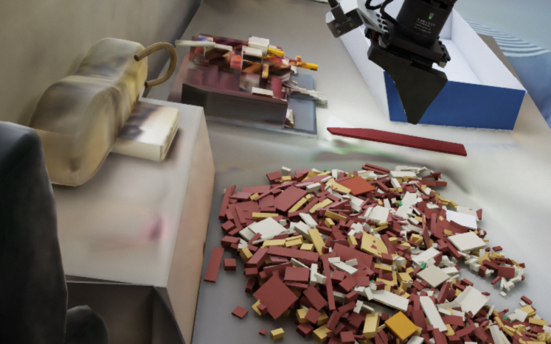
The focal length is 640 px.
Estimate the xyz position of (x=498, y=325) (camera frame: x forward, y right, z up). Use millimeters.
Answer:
(573, 201, -138)

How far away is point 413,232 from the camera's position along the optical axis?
67.5cm

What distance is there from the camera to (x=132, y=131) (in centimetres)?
59.1

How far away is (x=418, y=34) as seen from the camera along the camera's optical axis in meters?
0.759

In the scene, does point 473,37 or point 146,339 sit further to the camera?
point 473,37

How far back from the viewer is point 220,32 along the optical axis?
1108 millimetres

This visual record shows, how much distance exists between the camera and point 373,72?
3.160 ft

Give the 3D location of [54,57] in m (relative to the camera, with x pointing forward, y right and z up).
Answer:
(0.594, -0.202, 0.105)

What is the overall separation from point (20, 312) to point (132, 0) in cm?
61.2

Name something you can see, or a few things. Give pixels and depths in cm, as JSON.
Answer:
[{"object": "partly built model", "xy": [265, 97], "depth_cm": 82.7}, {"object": "long dark red plate", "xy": [387, 135], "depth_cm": 87.0}]

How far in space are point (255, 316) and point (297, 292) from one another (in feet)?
0.136

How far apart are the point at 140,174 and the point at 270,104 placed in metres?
0.292

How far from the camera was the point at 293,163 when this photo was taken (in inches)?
30.73

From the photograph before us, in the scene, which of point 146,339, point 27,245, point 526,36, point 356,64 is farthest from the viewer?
point 526,36

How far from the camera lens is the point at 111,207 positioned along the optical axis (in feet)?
1.711

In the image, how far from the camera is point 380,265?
0.591 m

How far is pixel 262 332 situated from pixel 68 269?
6.72 inches

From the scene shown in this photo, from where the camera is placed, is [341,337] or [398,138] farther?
[398,138]
